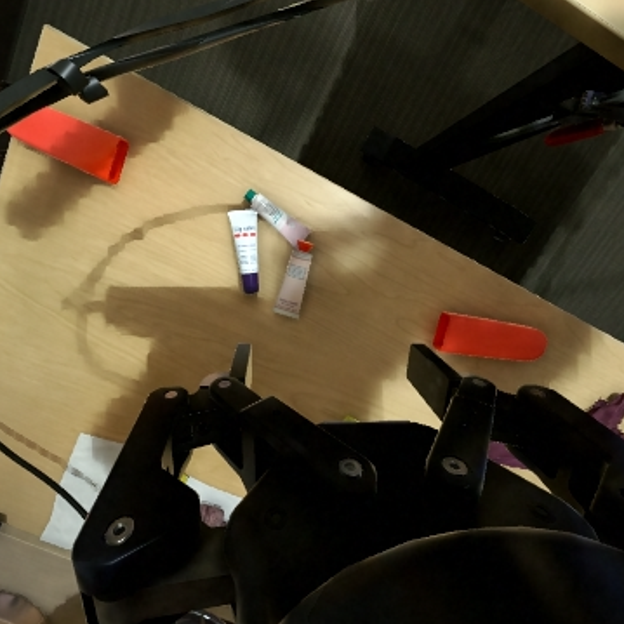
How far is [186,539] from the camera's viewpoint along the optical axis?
0.063m

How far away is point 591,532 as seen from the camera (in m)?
0.073

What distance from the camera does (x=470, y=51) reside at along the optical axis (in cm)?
92.6

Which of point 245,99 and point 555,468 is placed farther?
point 245,99

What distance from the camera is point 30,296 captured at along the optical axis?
0.915 feet

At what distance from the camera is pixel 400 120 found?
0.959 meters

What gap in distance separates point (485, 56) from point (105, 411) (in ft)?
4.500

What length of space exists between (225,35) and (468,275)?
310 millimetres

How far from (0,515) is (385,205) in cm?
113.7

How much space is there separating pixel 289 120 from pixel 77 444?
3.327ft

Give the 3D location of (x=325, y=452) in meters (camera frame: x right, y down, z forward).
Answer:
(0.002, 0.034, 0.076)

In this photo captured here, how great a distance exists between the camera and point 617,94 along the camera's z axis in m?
0.312

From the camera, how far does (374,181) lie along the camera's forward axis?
3.294 feet

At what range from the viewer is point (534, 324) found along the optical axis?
34.7 centimetres

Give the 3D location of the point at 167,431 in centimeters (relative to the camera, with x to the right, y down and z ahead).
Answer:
(-4.4, 3.4, 8.4)

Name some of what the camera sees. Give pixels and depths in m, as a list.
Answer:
- pink tube (289, 296): 0.299 m
- red elongated case (449, 329): 0.316 m
- small white tube (272, 211): 0.271 m

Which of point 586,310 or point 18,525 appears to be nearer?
point 18,525

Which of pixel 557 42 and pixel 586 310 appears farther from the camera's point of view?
pixel 586 310
